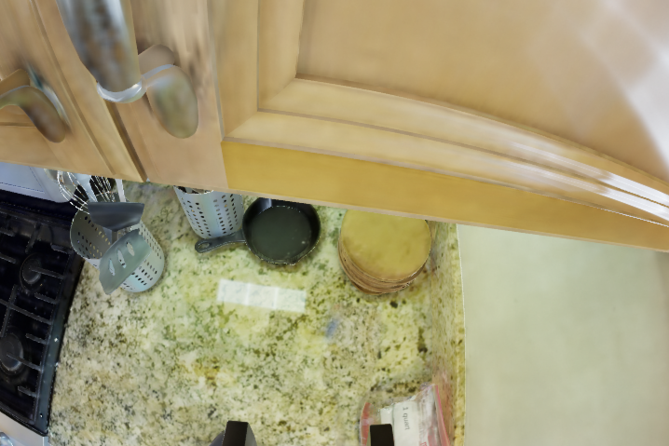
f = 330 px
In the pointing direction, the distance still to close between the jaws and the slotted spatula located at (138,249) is ten inches.
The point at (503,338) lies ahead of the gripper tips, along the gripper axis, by ten inches.
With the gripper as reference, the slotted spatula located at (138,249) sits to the left.
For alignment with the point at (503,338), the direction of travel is right.
